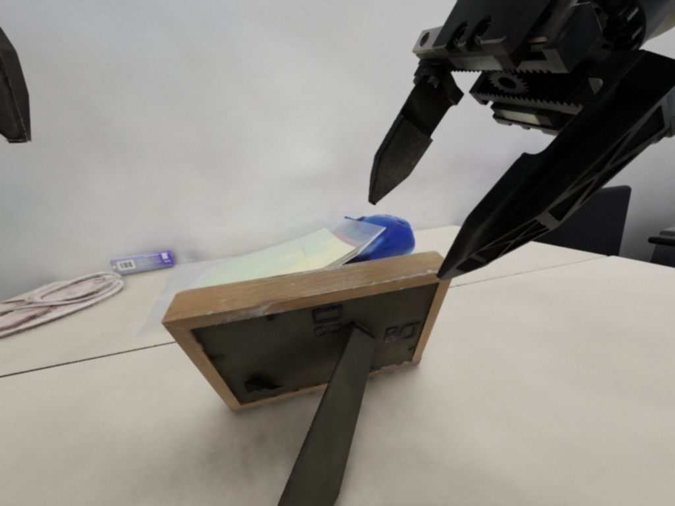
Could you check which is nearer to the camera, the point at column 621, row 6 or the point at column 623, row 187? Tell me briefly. Pretty sure it's the point at column 621, row 6.
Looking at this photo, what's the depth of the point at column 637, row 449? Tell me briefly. Its depth is about 133 mm.
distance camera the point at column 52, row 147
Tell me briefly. Its depth is about 510 mm.
